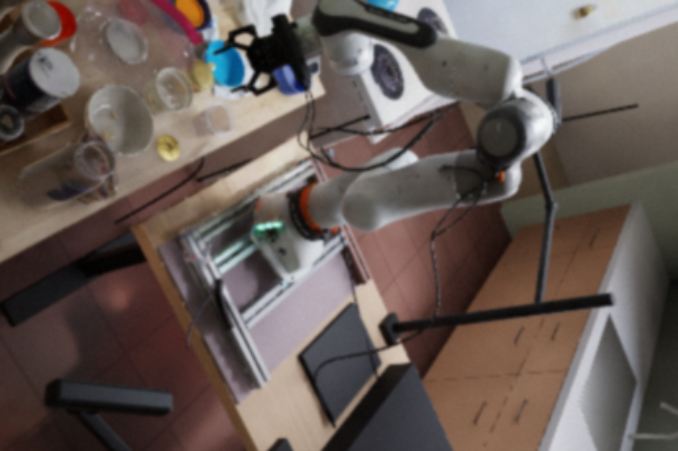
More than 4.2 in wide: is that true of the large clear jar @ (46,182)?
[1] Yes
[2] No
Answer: 2
